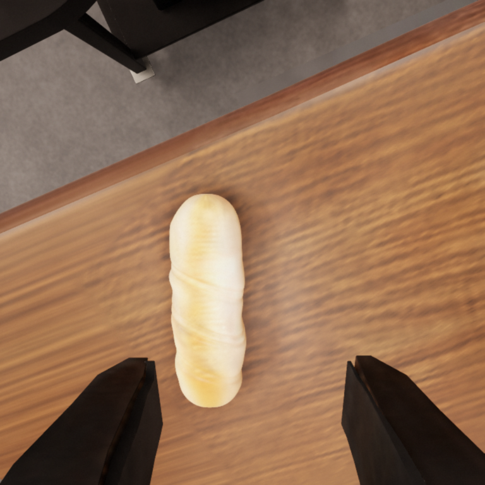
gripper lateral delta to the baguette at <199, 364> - left 2.1 cm
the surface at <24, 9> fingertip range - 19.3 cm
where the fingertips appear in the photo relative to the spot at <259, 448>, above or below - above
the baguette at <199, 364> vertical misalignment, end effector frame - down 2.7 cm
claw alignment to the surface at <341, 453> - right 5.6 cm / down 11.2 cm
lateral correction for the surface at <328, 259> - right 3.7 cm
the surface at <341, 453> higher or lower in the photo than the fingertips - lower
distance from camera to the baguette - 13.5 cm
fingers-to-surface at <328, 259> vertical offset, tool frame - up 1.0 cm
